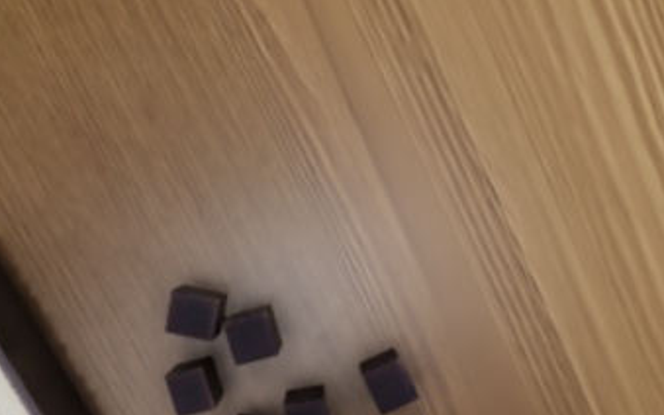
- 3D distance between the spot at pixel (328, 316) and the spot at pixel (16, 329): 7.6 centimetres
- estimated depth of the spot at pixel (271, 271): 11.6 centimetres
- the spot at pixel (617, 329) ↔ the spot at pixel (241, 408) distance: 10.0 centimetres
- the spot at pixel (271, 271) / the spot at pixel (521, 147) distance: 6.9 centimetres
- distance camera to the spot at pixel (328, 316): 11.5 centimetres
